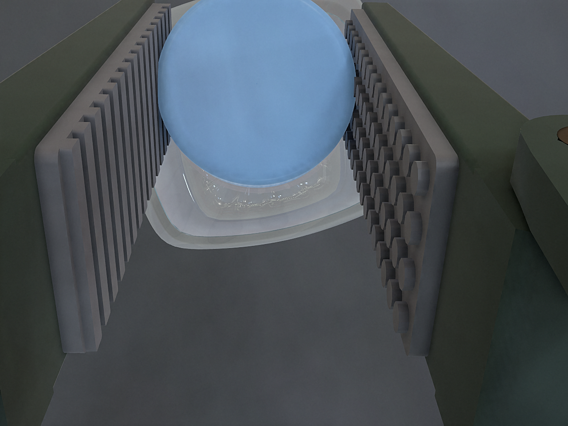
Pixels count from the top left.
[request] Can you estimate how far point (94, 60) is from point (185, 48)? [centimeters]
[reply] 2.6 cm
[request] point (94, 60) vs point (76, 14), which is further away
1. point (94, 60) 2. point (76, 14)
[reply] 2
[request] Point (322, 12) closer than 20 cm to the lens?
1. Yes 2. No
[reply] 1
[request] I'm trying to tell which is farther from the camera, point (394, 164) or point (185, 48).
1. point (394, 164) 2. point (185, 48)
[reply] 2
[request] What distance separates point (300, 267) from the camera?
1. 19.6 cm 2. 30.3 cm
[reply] 2
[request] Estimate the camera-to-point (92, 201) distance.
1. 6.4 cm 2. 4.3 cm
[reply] 1
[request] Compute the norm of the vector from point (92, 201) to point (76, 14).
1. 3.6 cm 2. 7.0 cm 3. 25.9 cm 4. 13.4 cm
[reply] 3
